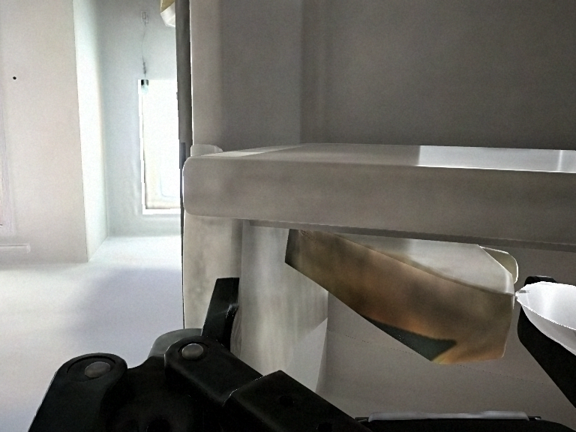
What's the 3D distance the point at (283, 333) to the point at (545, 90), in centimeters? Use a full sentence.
Taking depth into account, the point at (283, 333) and the point at (545, 90) are 17.2 centimeters apart.
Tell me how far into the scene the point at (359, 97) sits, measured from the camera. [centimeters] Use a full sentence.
The point at (359, 97) has a depth from the camera of 27.9 centimeters.
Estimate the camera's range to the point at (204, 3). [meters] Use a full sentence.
The z-distance from the camera to the point at (204, 3) is 0.206 meters.
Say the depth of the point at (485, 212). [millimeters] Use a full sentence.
Seen from the camera, the point at (485, 212) lies at a depth of 150 millimeters.
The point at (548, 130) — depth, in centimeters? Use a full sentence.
The camera is separated from the point at (548, 130) by 25.1 centimeters.
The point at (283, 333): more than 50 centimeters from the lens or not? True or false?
False.
